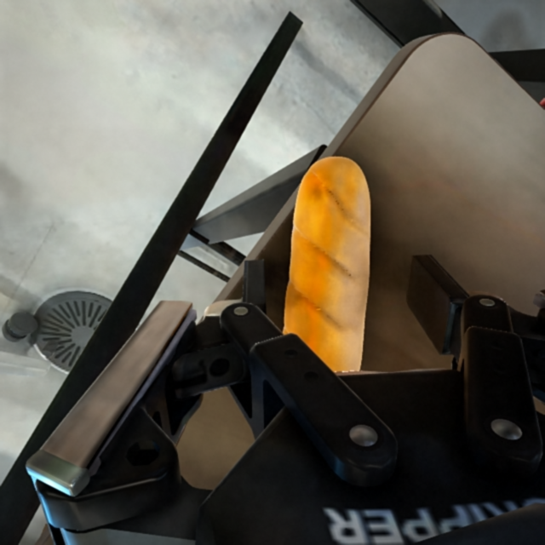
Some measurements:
Which direction and how far sideways to align the fingertips with pixel <123, 328>? Give it in cm. Say it as you would aloud.
fifteen centimetres to the left
Pixel <218, 297>, left of the hand or right of it?
left
State the lateral offset of pixel <234, 252> with respect to the gripper tips. Give it in cm. Say it as you would aloud.
six centimetres to the left
how far forward along the gripper's axis is pixel <234, 252> relative to the finger tips
Give it in cm. Say it as you would aloud.
thirty-three centimetres
What is the depth gap between the gripper fingertips and pixel <123, 328>, along the approach direction only? Give it in cm. Say it as you would aloud.
eighteen centimetres
vertical offset of pixel <123, 328> from the tool axis in the tool frame? Give it in cm. Say it as you would aloud.
fourteen centimetres down
